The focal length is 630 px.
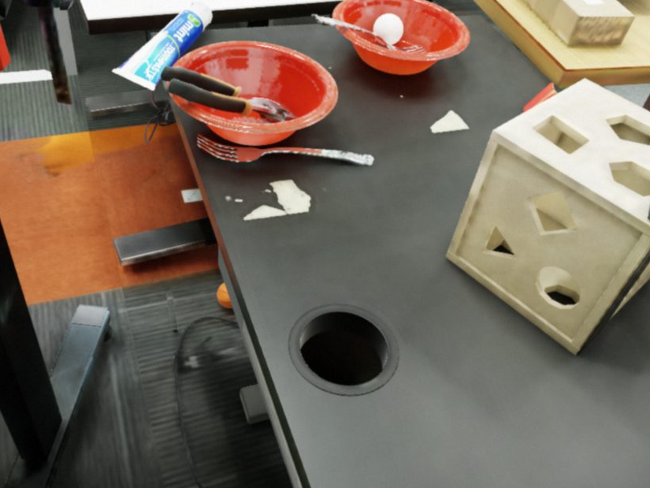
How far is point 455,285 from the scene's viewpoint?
0.554 metres

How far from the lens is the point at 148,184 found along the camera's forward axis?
5.545ft

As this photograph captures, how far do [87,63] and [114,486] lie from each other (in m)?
1.452

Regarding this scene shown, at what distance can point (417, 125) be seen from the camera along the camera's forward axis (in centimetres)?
72.7

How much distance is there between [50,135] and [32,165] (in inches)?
5.39

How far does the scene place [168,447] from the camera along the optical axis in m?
1.187

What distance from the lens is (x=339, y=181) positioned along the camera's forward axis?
636 mm

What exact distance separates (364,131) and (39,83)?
1.606m

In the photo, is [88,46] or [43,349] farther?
[88,46]

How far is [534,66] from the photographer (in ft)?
2.845

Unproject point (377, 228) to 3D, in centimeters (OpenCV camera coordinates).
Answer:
(5.0, -1.5, 59.4)

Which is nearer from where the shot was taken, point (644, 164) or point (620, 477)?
point (620, 477)

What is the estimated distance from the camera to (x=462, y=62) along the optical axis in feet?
2.787

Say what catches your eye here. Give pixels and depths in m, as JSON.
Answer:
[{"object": "metal utensil", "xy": [354, 158], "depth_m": 0.658}, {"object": "blue toothpaste tube", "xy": [141, 65], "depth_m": 0.707}, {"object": "wooden shape sorter cube", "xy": [600, 230], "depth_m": 0.454}, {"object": "fork", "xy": [326, 20], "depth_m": 0.745}, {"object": "pliers", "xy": [189, 82], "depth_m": 0.631}]

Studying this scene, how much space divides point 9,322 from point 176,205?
2.776ft

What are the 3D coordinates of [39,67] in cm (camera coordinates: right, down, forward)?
(-92.1, -56.9, 201.4)

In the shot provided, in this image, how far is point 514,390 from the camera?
1.587ft
